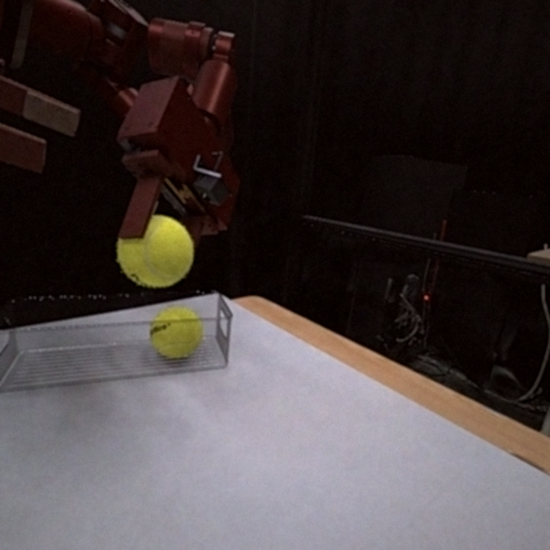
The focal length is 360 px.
If I'm looking through this camera, how far away is the yellow tennis ball at <174, 261>? In metres, please. Answer: 0.311 meters.
In this image, which is closer: the clear plastic bin at <50, 359> or the surface at <432, 512>? Answer: The surface at <432, 512>.
Give the depth of the surface at <514, 508> relative to the camera. In metres, please. Answer: 0.294 meters.
In this image, is the surface at <244, 365> over 0.85 meters away from the camera? Return a boolean. Answer: False
